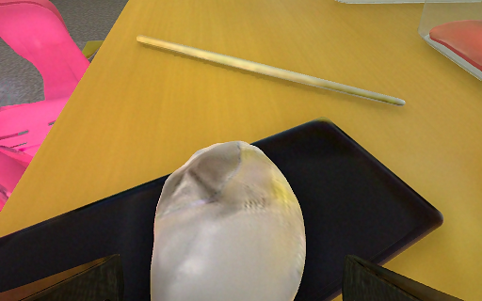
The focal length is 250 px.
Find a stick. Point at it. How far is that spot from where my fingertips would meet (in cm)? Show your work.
Where the fingertips would meet: pixel (229, 276), depth: about 7.3 cm
Stick: pixel (332, 86), depth: about 17.5 cm
Forward = object depth - fingertip depth = 17.5 - 7.3 = 10.2 cm
Right of the fingertips: about 6.7 cm
Down from the fingertips: about -8.2 cm
Distance = sqrt(forward^2 + right^2 + down^2) = sqrt(10.2^2 + 6.7^2 + (-8.2)^2) = 14.7 cm
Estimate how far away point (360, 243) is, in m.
0.092
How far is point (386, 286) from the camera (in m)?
0.050
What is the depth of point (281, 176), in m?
0.094
